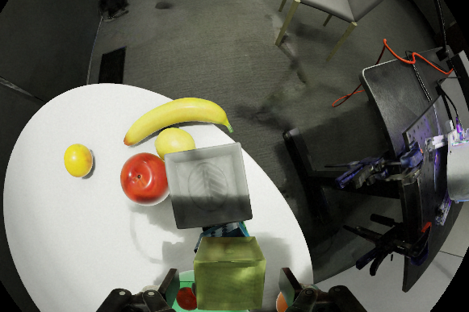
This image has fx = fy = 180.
Tell me whether the jaws would still fall short of the round yellow fruit at pixel (81, 160) once pushed 6.6 centimetres along their axis. Yes or no? Yes.
Up or down from the gripper's aim in the wrist cam: how far to the red tomato at pixel (147, 188)? Reply in plain English. On the wrist cam picture, the red tomato at pixel (147, 188) is away from where the fingers aim, vertically, by 6.9 centimetres up.
Under 13 centimetres from my fingertips to the yellow banana at pixel (161, 121)? Yes or no? No.
The gripper must shift which way to line up with the round yellow fruit at pixel (81, 160), left or right? Reply in plain English. To bring the tool in line with the round yellow fruit at pixel (81, 160), nudge it left.
What is the distance that the fingertips are from the spot at (400, 162)? Reply in plain English. Distance from the fingertips to the spot at (400, 162): 31.8 centimetres.
For a straight-on approach to the spot at (388, 156), what lateral and vertical repositioning does the gripper need first? Reply in plain English. Aligning the claw with the spot at (388, 156) in the gripper's own frame takes 34.0 centimetres to the right and 10.9 centimetres up.
Does the red tomato at pixel (147, 188) appear on the left or right relative to the tool tip? Reply in plain English. The lateral correction needed for the red tomato at pixel (147, 188) is to the left.
